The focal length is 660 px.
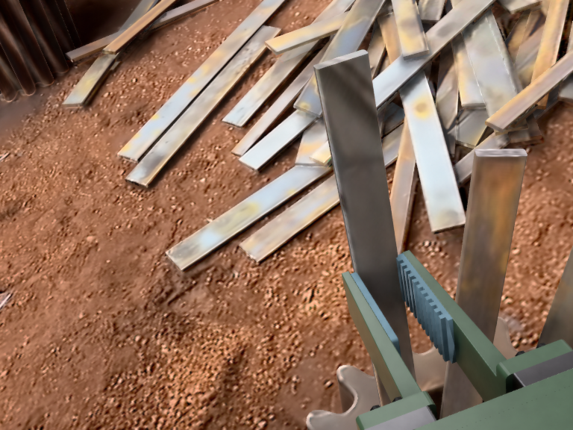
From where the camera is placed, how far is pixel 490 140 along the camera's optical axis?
0.676 metres

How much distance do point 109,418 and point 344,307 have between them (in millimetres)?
219

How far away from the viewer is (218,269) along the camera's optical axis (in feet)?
2.099

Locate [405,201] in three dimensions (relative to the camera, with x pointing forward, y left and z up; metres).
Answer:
(0.646, -0.116, 0.013)

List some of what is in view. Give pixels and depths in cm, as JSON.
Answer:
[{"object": "flat metal bar", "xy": [477, 250], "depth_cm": 30.7}, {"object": "stained flat bar", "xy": [409, 26], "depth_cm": 77.7}, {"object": "grey flat bar", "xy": [163, 148], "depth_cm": 76.1}, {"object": "long narrow bar", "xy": [354, 119], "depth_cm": 25.0}]

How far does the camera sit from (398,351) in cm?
25.5

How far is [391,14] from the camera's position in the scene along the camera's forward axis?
0.834 m

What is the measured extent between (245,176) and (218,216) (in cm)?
6.0

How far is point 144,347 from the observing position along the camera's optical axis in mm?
590

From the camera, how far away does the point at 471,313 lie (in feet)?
1.079

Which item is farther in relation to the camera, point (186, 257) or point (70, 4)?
point (70, 4)

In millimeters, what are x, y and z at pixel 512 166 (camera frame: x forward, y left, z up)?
(281, -96, 20)

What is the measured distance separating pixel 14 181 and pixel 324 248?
0.385 metres

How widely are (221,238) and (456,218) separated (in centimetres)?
22.7

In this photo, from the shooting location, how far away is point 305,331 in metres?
0.577

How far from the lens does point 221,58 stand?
0.862 metres

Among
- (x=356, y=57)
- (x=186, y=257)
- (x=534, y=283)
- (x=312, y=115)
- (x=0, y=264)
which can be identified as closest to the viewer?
(x=356, y=57)

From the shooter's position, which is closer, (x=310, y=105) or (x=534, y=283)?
(x=534, y=283)
